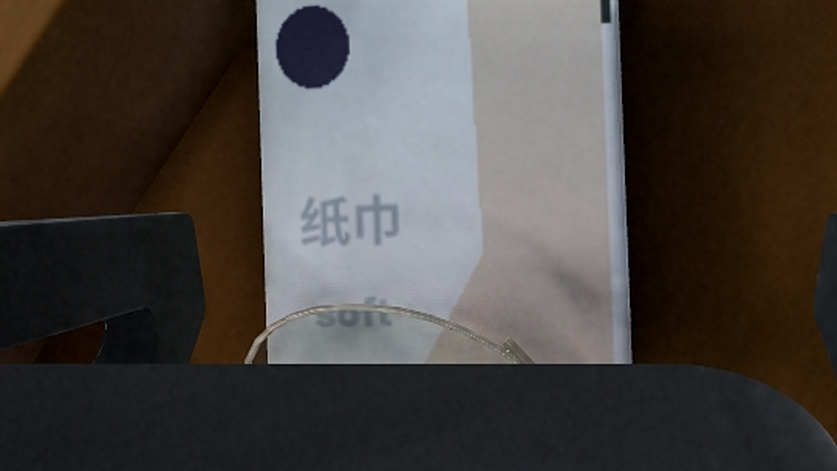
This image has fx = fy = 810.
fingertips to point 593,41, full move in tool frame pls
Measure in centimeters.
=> right by 1.5, then up by 1.9, then forward by 4.6
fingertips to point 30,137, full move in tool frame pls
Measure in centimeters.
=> left by 7.3, then up by 0.9, then forward by 2.5
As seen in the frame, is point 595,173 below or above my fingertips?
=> above
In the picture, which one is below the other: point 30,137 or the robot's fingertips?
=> the robot's fingertips
